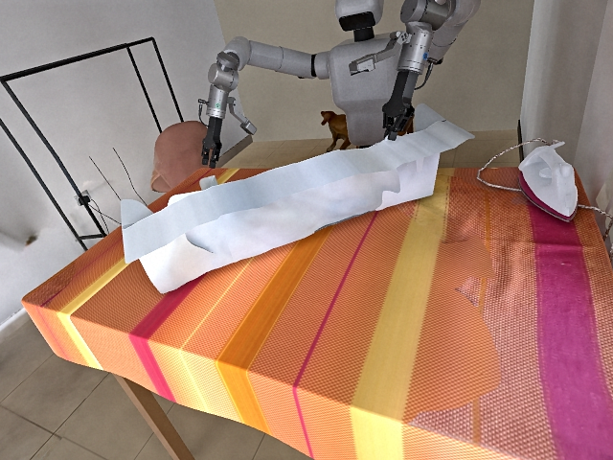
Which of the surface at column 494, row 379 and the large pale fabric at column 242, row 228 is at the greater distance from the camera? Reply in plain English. The large pale fabric at column 242, row 228 is farther.
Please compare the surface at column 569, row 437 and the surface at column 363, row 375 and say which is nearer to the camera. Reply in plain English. The surface at column 569, row 437 is nearer the lens.
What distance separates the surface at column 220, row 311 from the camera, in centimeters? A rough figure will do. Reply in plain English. Its depth is about 80 cm.
